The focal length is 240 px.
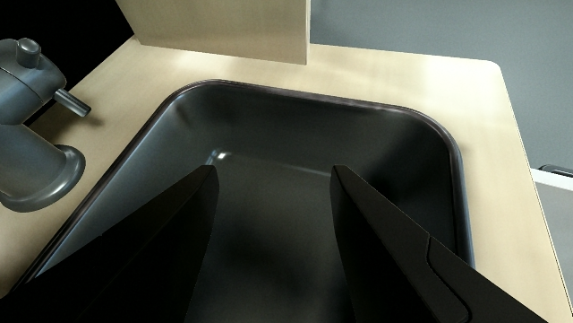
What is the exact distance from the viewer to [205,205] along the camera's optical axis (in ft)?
0.22

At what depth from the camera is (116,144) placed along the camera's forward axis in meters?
0.17

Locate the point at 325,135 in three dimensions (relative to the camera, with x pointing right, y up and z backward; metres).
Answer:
(0.033, 0.022, -0.204)

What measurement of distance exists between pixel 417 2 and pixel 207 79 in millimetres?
1676

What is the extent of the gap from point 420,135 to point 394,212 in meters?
0.14

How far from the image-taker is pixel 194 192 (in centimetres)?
6.1

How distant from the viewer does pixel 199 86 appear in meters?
0.20

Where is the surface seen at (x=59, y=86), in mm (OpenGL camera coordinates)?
(-135, 45, -144)

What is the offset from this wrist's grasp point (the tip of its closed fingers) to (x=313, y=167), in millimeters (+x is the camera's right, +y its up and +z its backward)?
(30, 0, -154)

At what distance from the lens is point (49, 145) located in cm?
14.8

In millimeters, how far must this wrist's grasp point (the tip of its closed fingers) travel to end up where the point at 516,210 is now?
137

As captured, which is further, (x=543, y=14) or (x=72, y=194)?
(x=543, y=14)

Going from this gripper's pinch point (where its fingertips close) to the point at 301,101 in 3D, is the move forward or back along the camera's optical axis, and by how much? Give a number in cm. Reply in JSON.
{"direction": "forward", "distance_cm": 10.6}

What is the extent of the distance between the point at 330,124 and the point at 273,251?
113 mm

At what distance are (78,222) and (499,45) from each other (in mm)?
1591

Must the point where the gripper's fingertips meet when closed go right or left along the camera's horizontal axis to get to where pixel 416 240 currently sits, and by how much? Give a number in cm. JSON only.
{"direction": "right", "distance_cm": 2.8}

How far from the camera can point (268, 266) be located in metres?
0.19

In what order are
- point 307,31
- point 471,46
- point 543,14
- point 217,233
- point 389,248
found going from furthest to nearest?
point 543,14
point 471,46
point 217,233
point 307,31
point 389,248

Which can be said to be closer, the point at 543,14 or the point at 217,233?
the point at 217,233

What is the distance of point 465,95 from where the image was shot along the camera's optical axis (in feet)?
0.58

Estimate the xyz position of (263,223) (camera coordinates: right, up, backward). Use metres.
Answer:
(-0.020, -0.054, -0.211)

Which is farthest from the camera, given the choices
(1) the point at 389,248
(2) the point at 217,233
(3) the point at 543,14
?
(3) the point at 543,14

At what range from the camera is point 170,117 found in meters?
0.19

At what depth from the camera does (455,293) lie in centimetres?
3.5

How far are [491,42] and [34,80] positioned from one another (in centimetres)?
158.3

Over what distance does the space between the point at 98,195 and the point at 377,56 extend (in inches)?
9.11

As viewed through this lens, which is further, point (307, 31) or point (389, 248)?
point (307, 31)
